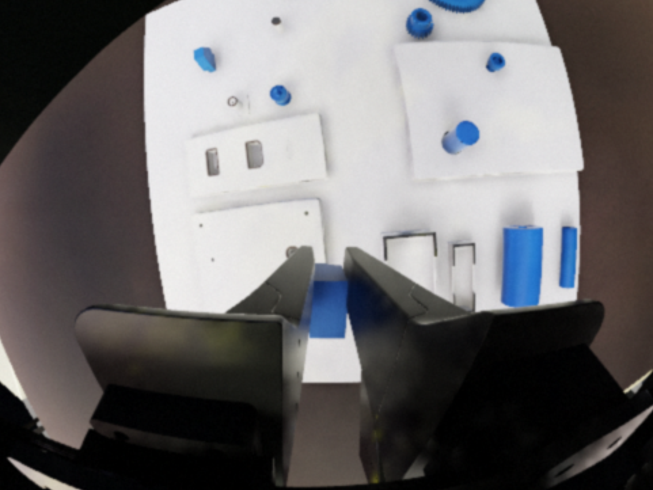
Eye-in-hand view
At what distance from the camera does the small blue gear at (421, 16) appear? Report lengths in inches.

7.9 inches

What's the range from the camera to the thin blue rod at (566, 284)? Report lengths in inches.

8.4 inches

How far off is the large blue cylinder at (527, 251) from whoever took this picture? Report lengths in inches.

7.8 inches

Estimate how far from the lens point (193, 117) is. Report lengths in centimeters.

24.7 centimeters

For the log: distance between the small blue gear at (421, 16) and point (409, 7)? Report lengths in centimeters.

2.2 centimeters

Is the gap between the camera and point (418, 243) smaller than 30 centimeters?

yep

